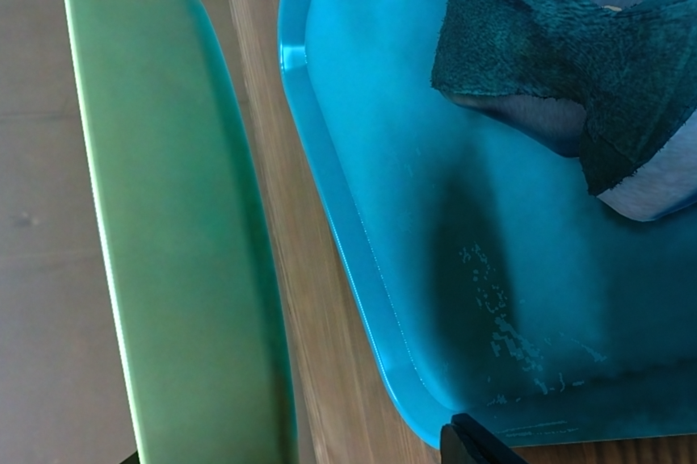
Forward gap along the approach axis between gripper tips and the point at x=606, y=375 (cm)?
6.1 centimeters.

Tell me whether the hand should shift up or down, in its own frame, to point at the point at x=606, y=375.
Down.

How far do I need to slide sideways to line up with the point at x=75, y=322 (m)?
Left: 0.241 meters.

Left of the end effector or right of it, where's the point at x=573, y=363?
Right.

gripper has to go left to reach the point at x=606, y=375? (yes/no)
No.

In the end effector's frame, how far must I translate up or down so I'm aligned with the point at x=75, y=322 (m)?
Down: 0.169 meters.

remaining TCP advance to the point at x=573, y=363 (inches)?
2.8 inches.

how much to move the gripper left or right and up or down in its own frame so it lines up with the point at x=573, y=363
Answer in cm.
Right: 8.7 centimeters / down: 3.3 centimeters.

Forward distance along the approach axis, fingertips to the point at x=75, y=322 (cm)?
31.8 centimeters.

